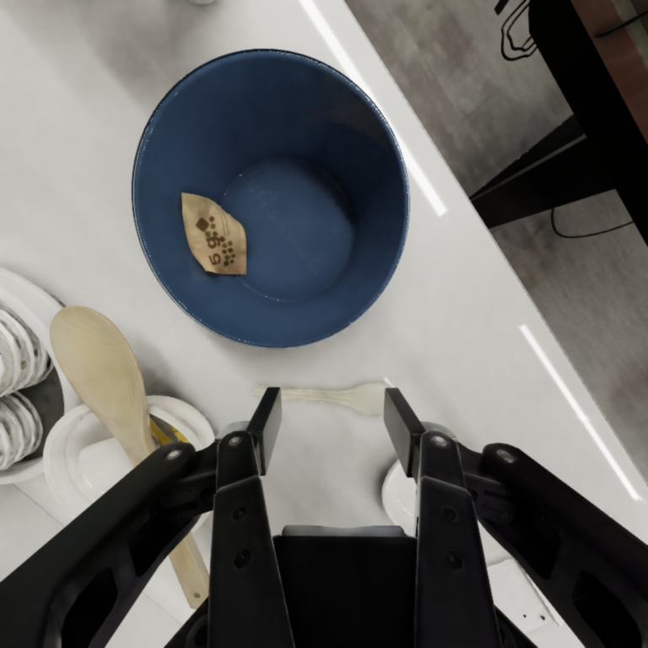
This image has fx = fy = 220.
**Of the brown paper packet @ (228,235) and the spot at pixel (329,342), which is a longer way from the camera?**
The spot at pixel (329,342), it's more distant.

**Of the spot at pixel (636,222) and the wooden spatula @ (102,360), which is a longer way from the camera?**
The spot at pixel (636,222), it's more distant.

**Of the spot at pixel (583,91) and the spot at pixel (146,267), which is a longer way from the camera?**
The spot at pixel (583,91), it's more distant.

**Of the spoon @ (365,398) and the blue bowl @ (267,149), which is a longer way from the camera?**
The spoon, it's more distant.

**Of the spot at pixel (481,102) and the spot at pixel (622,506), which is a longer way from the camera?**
The spot at pixel (481,102), it's more distant.

